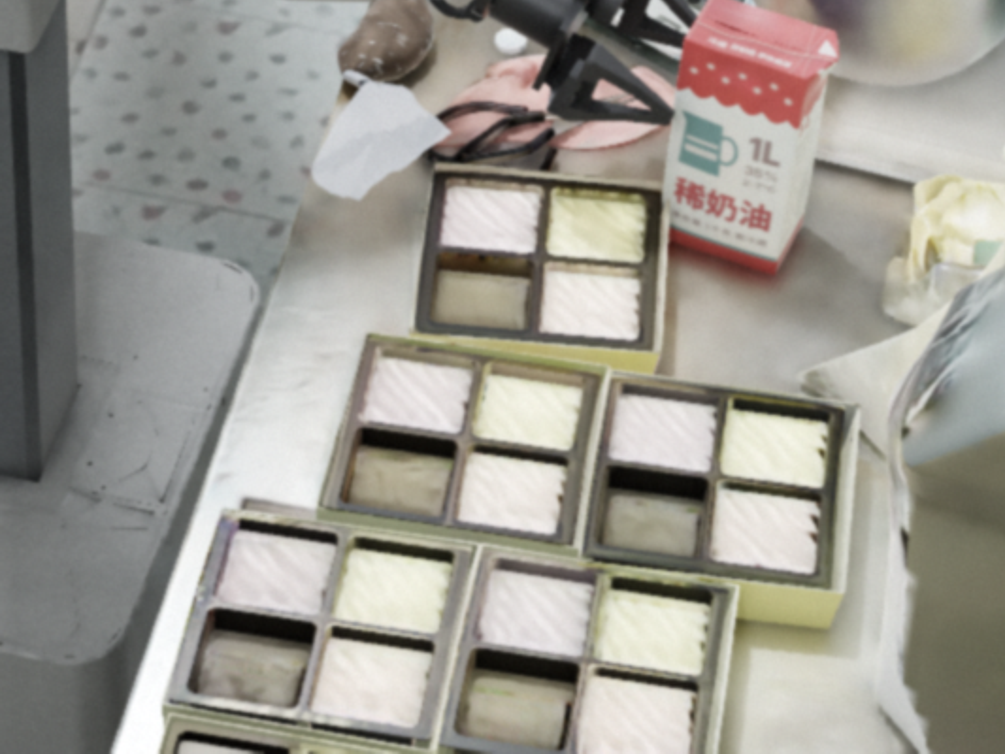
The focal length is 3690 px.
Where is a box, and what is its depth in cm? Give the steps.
Location: (604, 261)
Edges: (422, 244), (665, 279)
Apparent size = √((665 − 422)² + (279 − 244)²) = 246 px
Actual size ≈ 17.8 cm
Distance from the camera = focal length × actual size ÷ apparent size = 3690 × 17.8 ÷ 246 = 267.0 cm
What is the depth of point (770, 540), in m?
2.497
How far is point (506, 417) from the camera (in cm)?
256.8
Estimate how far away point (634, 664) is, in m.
2.417
